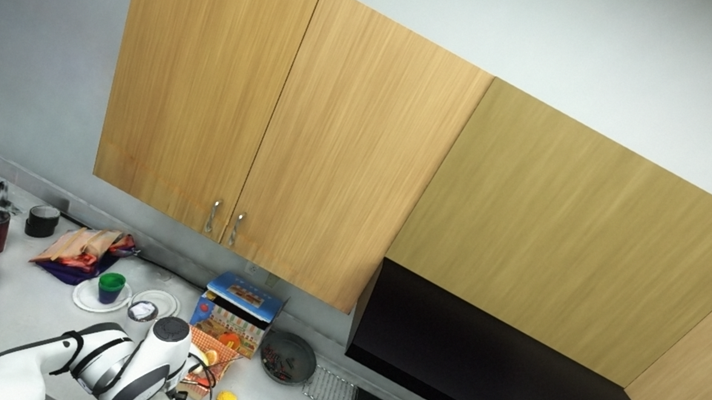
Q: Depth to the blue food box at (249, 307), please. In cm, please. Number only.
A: 122.8
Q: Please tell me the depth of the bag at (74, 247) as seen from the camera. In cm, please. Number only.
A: 128.6
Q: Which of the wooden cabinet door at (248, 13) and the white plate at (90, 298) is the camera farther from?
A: white plate
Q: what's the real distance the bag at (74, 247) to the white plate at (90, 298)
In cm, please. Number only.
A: 23.7
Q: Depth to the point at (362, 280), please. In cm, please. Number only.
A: 96.4
